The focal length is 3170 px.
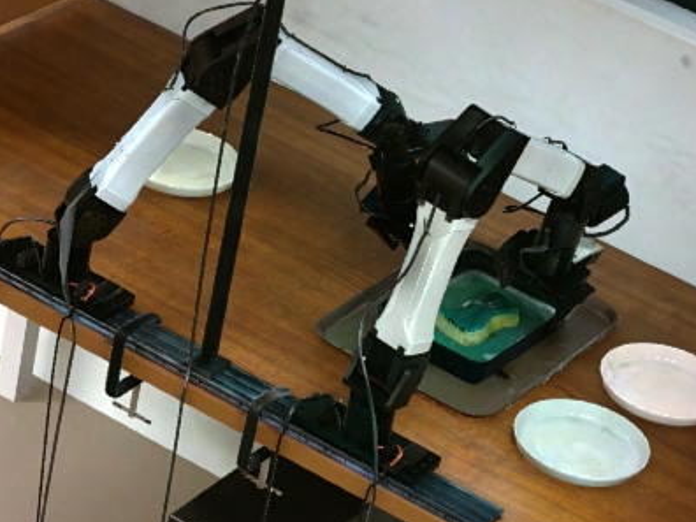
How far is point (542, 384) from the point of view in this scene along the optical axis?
14.254 feet

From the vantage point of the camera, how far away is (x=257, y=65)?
12.944 ft

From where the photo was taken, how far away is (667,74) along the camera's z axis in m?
4.56

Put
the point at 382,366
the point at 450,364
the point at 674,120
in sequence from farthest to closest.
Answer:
the point at 674,120 → the point at 450,364 → the point at 382,366

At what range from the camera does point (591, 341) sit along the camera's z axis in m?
4.45

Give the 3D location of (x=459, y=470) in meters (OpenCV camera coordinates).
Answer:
(0.145, 0.272, 4.124)

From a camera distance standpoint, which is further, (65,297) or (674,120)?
(674,120)

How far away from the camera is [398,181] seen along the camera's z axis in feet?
14.04

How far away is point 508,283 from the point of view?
452.1cm

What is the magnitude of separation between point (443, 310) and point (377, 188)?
0.632 ft

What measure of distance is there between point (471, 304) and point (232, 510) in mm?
455

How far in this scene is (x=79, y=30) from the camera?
4.99m

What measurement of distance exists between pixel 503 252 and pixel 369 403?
0.39m

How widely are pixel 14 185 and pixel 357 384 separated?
738 millimetres

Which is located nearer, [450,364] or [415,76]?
[450,364]

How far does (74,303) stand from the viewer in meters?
4.25

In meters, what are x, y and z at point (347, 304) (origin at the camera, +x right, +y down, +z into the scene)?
(-0.001, 0.061, 4.399)
